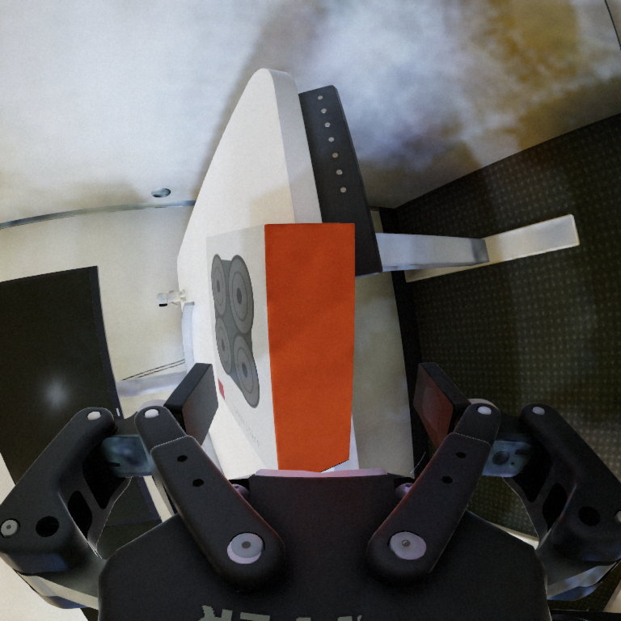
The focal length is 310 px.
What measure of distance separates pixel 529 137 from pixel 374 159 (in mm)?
487

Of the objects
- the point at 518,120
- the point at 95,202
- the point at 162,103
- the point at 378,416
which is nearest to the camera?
the point at 162,103

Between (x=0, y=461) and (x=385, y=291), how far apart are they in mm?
1508

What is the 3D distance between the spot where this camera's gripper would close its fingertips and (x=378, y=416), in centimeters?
111.1

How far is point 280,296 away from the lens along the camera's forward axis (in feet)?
0.377

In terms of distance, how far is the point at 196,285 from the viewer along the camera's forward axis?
1.715 feet

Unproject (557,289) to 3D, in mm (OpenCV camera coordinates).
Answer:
(750, -65, 724)

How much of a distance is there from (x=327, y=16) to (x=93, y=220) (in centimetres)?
80.1

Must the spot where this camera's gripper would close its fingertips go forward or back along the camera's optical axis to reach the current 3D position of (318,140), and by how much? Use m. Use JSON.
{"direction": "forward", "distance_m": 0.051}

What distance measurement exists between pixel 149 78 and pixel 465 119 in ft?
2.245

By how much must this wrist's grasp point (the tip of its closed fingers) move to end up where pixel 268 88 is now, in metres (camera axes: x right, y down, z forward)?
(-0.033, -0.191, 0.044)

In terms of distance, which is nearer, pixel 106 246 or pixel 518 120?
pixel 518 120

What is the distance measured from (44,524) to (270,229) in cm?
11.0

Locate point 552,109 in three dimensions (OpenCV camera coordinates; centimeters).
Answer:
(60.7, -50.4, 48.3)

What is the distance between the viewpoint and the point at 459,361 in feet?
3.587

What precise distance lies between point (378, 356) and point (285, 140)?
1071mm

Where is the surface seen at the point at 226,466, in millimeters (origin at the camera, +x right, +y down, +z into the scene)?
(-172, 322, 562)

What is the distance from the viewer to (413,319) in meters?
1.265

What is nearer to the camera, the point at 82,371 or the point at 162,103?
the point at 162,103

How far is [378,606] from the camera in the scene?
30 mm

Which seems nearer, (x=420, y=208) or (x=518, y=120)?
(x=518, y=120)

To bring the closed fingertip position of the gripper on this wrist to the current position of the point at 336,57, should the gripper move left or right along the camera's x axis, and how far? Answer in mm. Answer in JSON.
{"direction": "right", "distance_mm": 41}

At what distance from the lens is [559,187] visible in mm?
655

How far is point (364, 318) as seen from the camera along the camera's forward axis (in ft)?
3.771

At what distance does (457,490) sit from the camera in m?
0.047

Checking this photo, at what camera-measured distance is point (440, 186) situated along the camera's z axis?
1.048 m

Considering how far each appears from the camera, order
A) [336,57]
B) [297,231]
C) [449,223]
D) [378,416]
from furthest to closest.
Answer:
[378,416] > [449,223] > [336,57] > [297,231]
